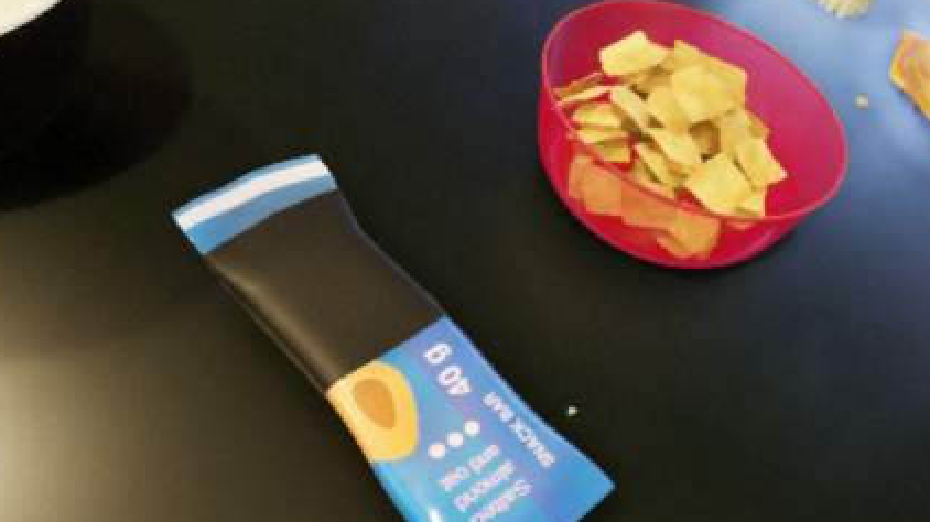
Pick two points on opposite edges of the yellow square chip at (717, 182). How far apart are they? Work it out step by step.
Physical span ≈ 2.0 cm
Edges: (701, 166), (739, 204)
Apparent span = sqrt((739 - 701)^2 + (204 - 166)^2) = 54 px
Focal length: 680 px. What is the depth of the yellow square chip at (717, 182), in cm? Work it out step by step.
Depth = focal length * physical span / apparent span = 680 * 2.0 / 54 = 25.2 cm
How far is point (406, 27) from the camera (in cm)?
30.0
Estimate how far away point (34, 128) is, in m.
0.190
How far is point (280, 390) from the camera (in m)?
0.189
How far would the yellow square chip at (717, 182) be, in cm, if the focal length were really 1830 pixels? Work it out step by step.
Depth = focal length * physical span / apparent span = 1830 * 2.0 / 54 = 67.8 cm
